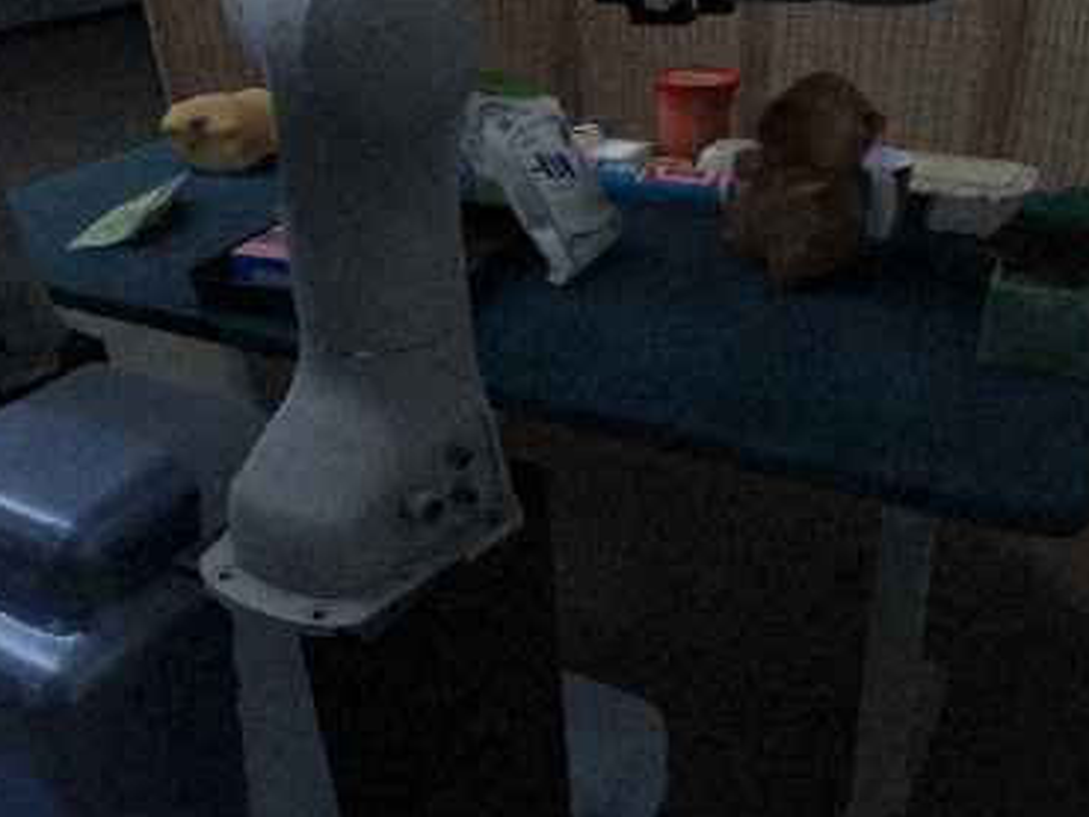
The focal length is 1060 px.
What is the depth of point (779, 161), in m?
1.055
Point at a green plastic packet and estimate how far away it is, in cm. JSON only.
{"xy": [137, 220], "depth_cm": 121.8}
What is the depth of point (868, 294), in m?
1.065
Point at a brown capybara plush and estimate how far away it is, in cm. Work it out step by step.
Location: (818, 190)
Edges: (776, 278), (826, 71)
Apparent size = √((826 - 776)² + (278 - 71)²) = 213 px
Physical size ≈ 20.5 cm
Depth = focal length × physical size / apparent size = 1060 × 20.5 / 213 = 102.0 cm
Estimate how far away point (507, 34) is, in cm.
225.3
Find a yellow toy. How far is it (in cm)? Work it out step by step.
Location: (232, 134)
Edges: (215, 94), (225, 171)
Apparent size = √((225 - 215)² + (171 - 94)²) = 78 px
Physical size ≈ 10.1 cm
Depth = focal length × physical size / apparent size = 1060 × 10.1 / 78 = 137.3 cm
